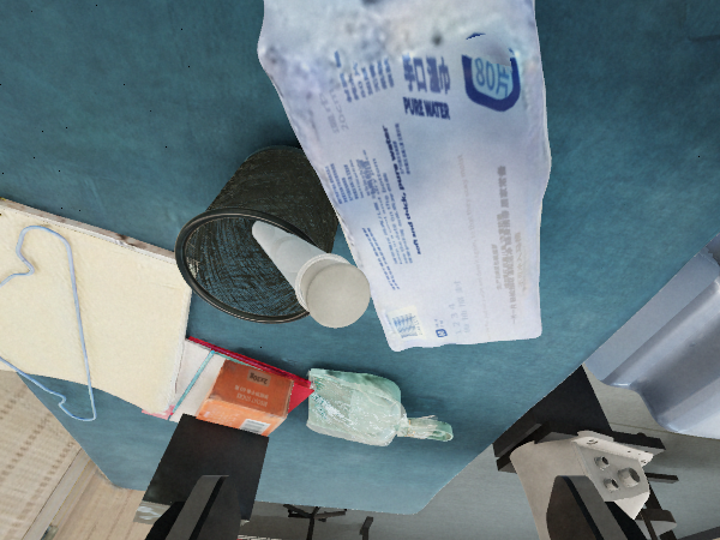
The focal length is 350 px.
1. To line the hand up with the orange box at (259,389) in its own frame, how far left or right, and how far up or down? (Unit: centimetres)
Left by 14.8 centimetres; down by 18.1 centimetres
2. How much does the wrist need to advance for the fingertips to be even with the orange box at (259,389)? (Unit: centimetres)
25.8 centimetres
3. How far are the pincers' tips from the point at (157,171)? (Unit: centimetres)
28.3 centimetres
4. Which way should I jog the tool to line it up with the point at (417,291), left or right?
Right
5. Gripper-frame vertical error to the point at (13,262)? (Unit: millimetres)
Down by 17 millimetres
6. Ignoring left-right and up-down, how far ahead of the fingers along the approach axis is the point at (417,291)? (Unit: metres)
0.117 metres
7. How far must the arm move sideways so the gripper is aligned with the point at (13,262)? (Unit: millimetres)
Left by 353 millimetres
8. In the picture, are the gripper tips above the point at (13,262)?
No
